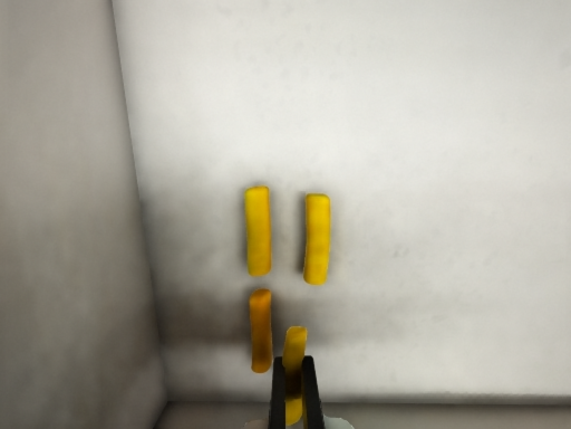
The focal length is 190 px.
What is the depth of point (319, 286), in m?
0.12
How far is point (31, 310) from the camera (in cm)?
6.6
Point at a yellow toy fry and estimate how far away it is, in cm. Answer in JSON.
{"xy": [260, 362], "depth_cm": 11.7}
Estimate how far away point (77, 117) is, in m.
0.08
